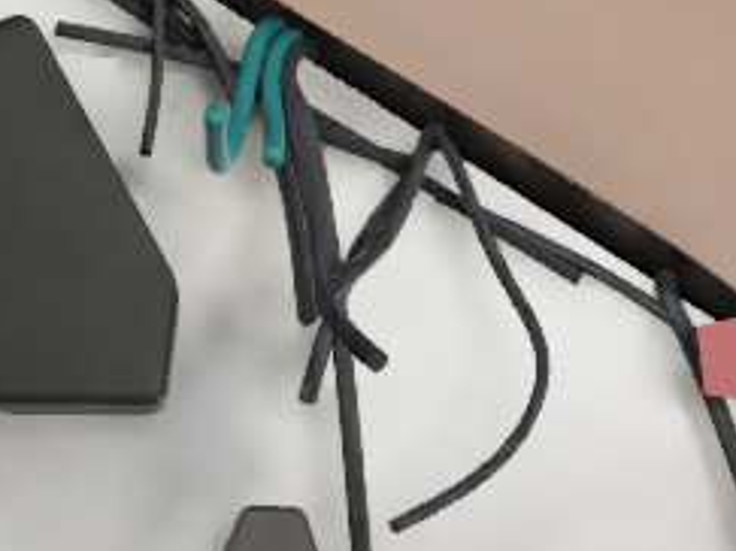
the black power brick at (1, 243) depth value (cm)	68
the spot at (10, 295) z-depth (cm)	68
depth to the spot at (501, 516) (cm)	70
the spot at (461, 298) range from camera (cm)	71
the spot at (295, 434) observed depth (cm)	70
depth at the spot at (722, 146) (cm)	71
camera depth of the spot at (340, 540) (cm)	70
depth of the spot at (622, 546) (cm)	71
